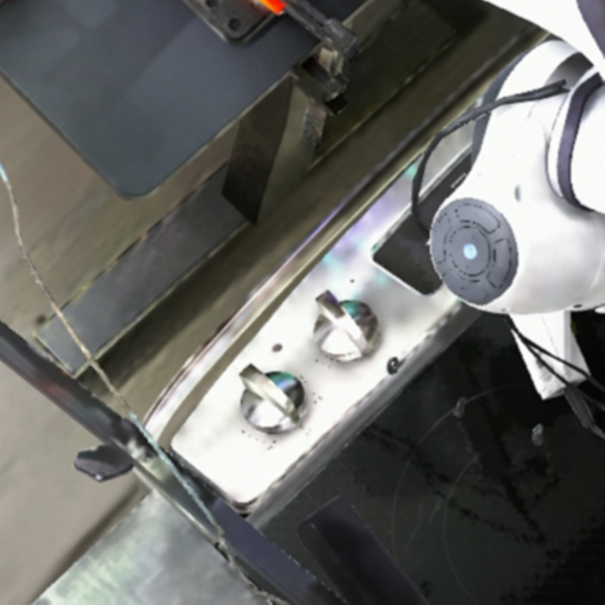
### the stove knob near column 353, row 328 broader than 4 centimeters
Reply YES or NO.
YES

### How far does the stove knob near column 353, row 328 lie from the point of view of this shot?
201 centimeters

